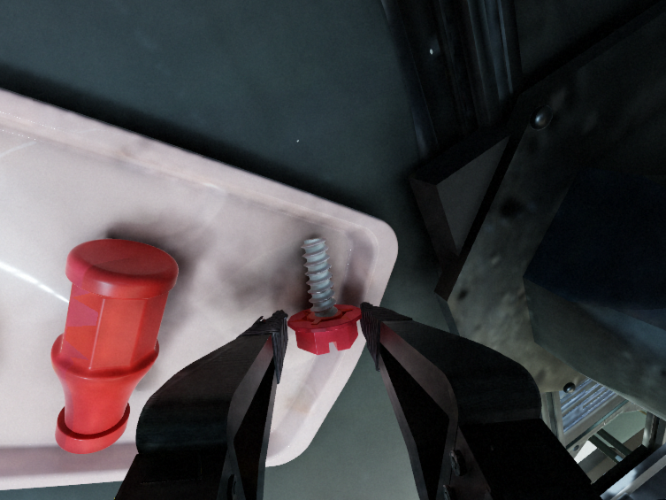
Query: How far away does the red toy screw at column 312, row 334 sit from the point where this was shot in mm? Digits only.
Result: 128
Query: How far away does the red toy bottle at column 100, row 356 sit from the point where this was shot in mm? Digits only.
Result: 99
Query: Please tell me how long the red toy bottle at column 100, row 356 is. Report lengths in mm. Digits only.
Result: 78
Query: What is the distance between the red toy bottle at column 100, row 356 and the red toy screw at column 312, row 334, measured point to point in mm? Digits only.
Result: 72
